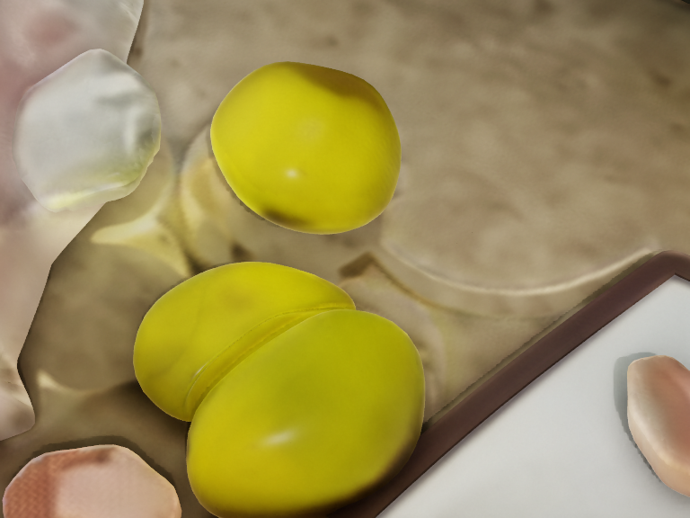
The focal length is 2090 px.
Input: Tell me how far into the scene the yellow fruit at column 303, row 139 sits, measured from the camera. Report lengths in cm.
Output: 49.2 centimetres.
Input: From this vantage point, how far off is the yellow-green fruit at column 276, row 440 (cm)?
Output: 44.3 centimetres.
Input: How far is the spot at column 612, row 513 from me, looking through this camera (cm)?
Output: 45.5 centimetres.
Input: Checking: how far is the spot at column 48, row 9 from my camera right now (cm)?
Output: 53.3 centimetres.
